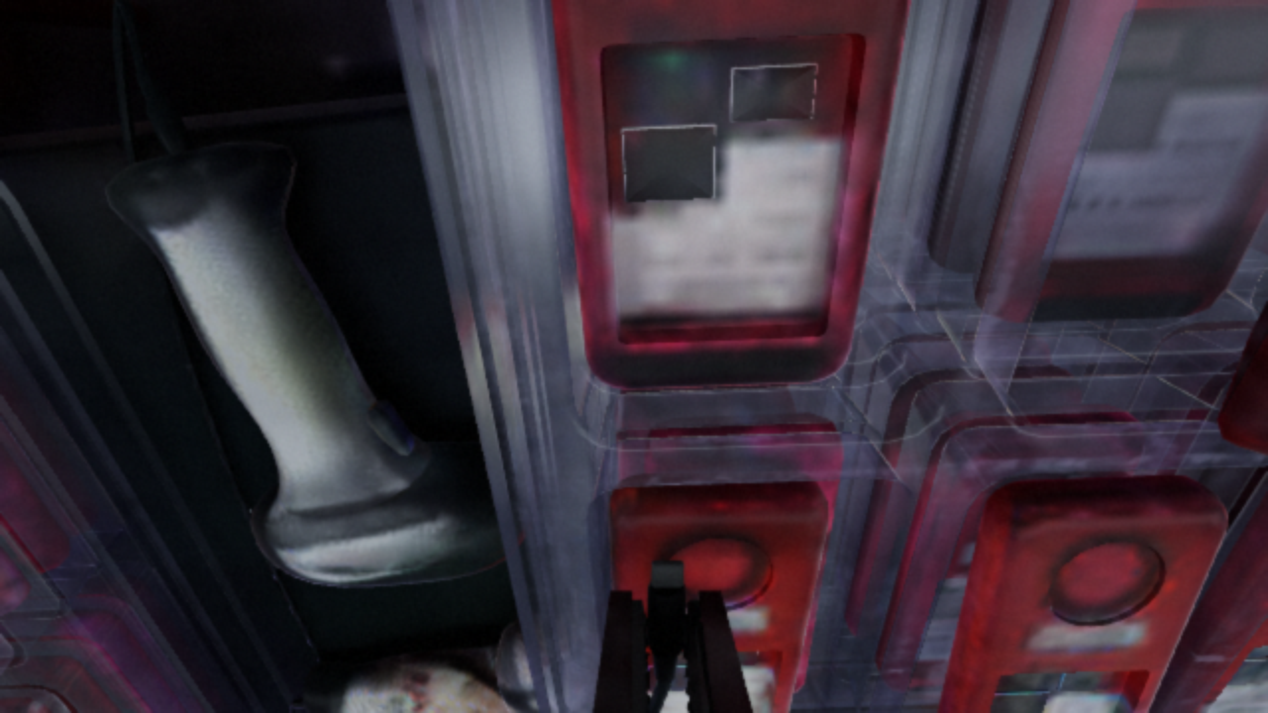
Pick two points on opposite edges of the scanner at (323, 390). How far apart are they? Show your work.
Actual size ~ 13.6 cm
Endpoints: (217, 144), (408, 584)
Apparent size = sqrt((408 - 217)**2 + (584 - 144)**2) = 480 px
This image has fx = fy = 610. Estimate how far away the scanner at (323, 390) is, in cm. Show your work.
Depth = focal length * actual size / apparent size = 610 * 13.6 / 480 = 17.3 cm
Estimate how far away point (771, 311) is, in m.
0.113
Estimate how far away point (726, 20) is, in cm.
8.5
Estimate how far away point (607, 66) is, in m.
0.092
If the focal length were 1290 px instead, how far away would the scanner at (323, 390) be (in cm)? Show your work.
Depth = focal length * actual size / apparent size = 1290 * 13.6 / 480 = 36.5 cm
